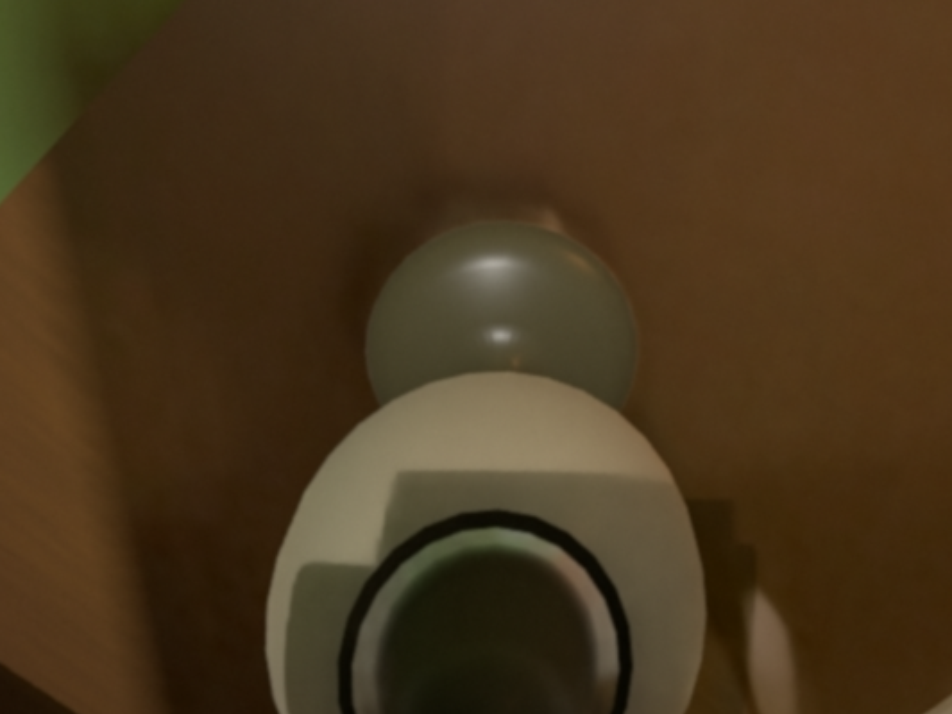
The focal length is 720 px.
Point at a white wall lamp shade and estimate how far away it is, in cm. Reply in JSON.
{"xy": [543, 621], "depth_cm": 11.6}
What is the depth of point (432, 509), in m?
0.141
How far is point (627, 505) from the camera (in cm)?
15.3
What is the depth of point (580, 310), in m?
0.267
